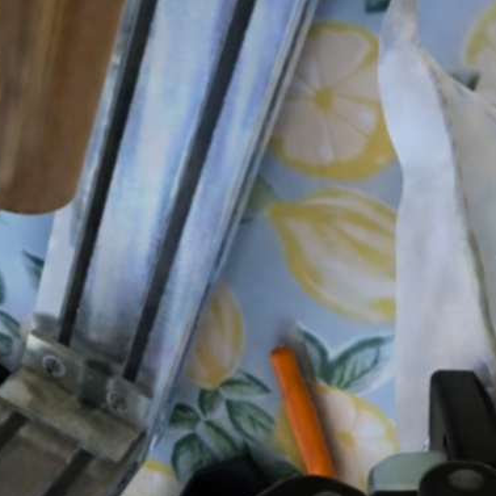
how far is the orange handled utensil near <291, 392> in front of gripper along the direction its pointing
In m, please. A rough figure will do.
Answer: 0.30
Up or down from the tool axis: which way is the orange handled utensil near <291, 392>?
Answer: down
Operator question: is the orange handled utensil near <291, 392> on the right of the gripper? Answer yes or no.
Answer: No.
